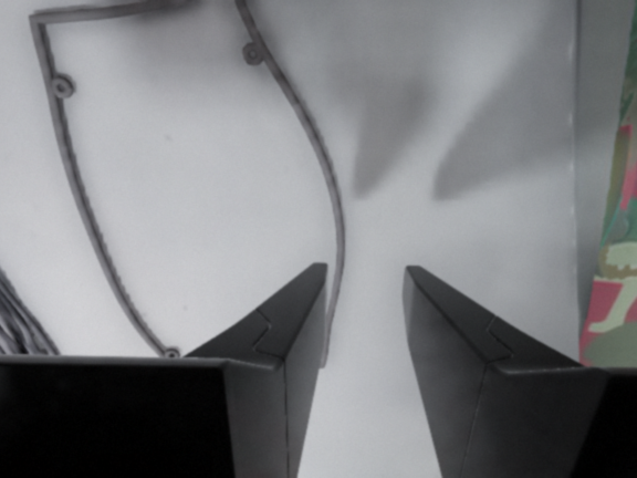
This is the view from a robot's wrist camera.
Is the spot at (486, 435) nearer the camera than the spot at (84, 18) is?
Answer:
Yes.
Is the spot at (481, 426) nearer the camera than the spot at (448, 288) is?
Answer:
Yes.
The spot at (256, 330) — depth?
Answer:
About 70 millimeters.
